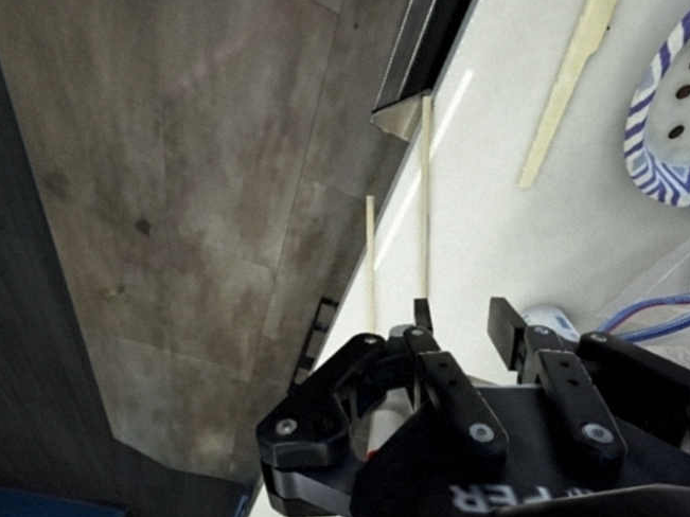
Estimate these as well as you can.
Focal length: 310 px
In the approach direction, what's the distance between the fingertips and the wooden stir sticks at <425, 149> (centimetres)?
13.3 centimetres
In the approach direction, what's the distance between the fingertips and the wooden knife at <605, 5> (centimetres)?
10.5 centimetres
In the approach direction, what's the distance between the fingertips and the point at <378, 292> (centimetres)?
18.4 centimetres
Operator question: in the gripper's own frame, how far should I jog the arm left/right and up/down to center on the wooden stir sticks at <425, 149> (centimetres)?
left 0.9 centimetres, up 9.0 centimetres
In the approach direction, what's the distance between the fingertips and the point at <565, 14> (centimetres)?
11.0 centimetres
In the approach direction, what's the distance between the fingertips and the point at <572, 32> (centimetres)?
11.3 centimetres
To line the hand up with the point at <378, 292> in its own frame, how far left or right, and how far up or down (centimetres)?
left 5.2 centimetres, down 5.6 centimetres
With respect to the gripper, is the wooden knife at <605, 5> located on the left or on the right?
right
